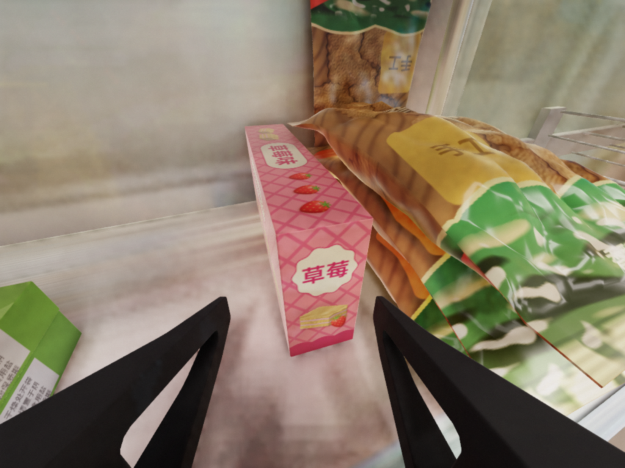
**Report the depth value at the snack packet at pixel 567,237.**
About 8.6 centimeters from the camera.

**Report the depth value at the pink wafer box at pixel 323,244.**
About 9.4 centimeters from the camera.

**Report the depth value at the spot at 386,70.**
About 23.9 centimeters from the camera.

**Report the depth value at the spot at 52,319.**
About 13.0 centimeters from the camera.

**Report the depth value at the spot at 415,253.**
About 11.4 centimeters from the camera.

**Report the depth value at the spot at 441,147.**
About 10.5 centimeters from the camera.

